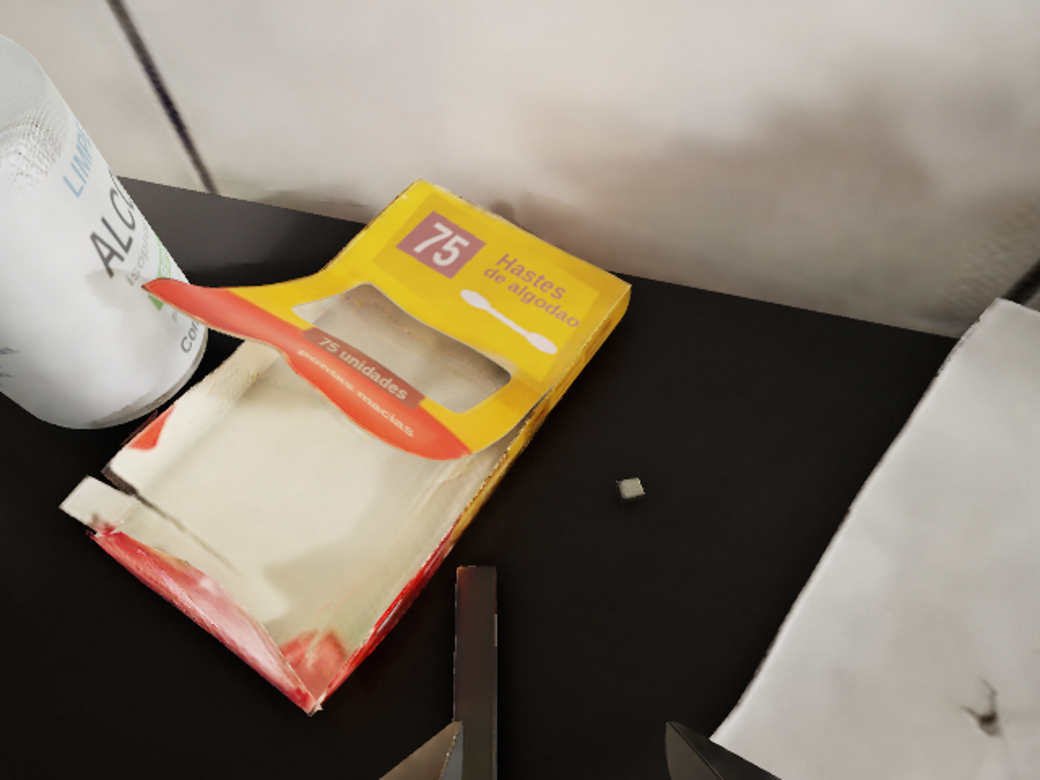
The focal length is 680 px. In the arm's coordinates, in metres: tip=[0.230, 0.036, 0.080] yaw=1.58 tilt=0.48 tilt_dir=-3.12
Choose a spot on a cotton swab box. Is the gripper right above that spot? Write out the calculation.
Cotton swab box: pixel (251, 524)
Going straight down, the gripper lands at: (548, 753)
Gap right in the picture ≈ -0.081 m
Gap up in the picture ≈ 0.056 m
Picture right, in the arm's axes = (cos(yaw), sin(yaw)) = (cos(1.58), sin(1.58)) = (-0.009, 1.000)
Picture up, in the arm's axes = (-sin(yaw), cos(yaw)) = (-1.000, -0.009)
Move = gap right × picture right + gap up × picture up = -0.081 × (-0.009, 1.000) + 0.056 × (-1.000, -0.009) = (-0.055, -0.082) m
Target = tip + move = (0.230, 0.036) + (-0.055, -0.082) = (0.175, -0.046) m
Distance to move = √((-0.055)² + (-0.082)²) = 0.099 m
Lined up (within 0.02 m)? 0.099 ≥ 0.02, so no
